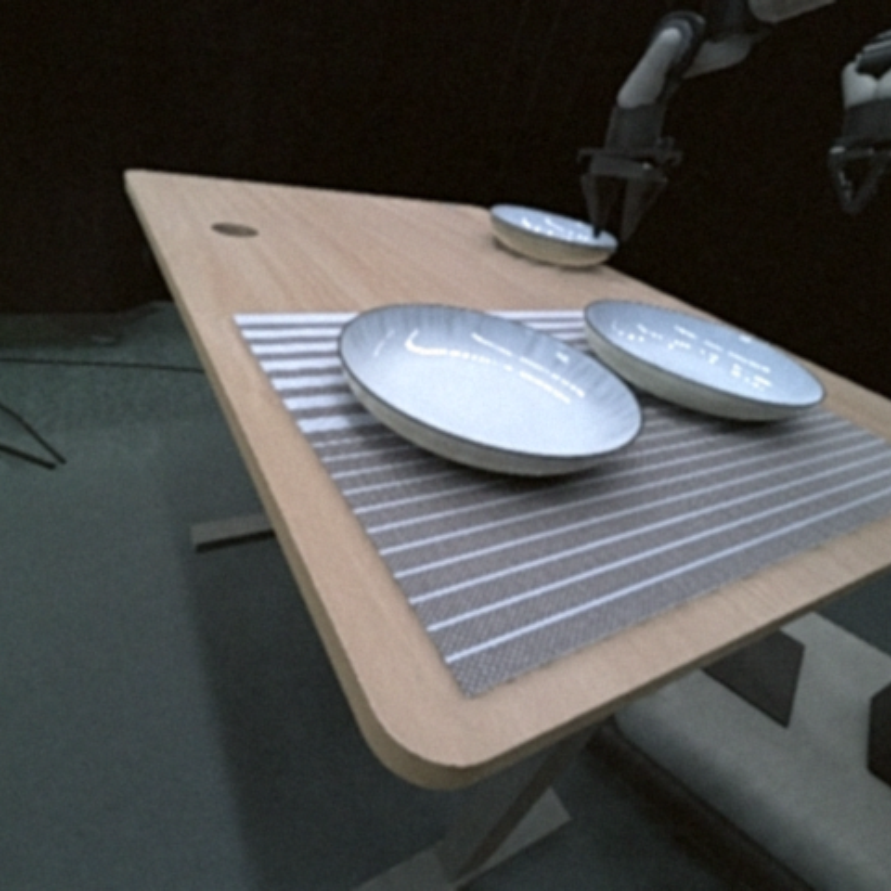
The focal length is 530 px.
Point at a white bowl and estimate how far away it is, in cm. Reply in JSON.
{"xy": [505, 387], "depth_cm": 35.0}
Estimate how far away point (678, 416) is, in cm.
37.9
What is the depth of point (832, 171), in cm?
76.8
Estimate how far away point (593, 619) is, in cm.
20.9
